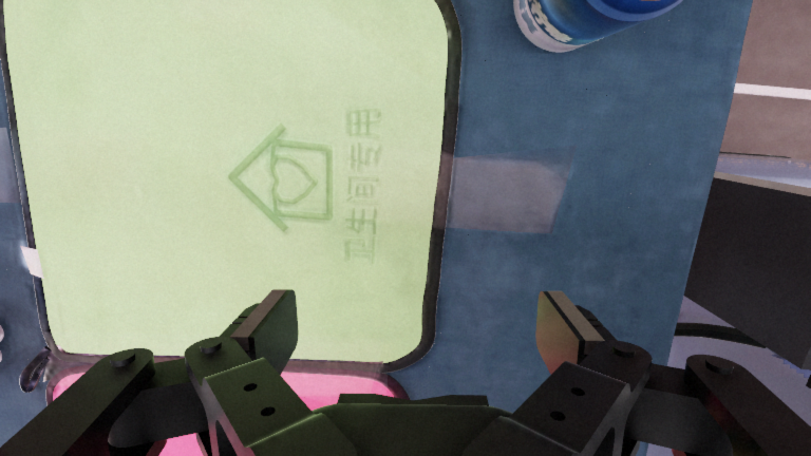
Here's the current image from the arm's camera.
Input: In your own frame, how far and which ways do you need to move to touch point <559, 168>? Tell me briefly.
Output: The move is 10.2cm right, 3.6cm up and 16.4cm forward.
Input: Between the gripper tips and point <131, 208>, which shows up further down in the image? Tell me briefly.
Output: In the image, the gripper tips appear further down.
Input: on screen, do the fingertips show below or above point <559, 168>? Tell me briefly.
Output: The fingertips appear below point <559, 168> in the picture.
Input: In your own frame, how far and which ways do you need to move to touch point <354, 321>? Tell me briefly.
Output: The move is 4.9cm left, 8.3cm down and 15.6cm forward.
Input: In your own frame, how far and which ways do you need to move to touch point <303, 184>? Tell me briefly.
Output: The move is 8.2cm left, 2.5cm up and 15.2cm forward.
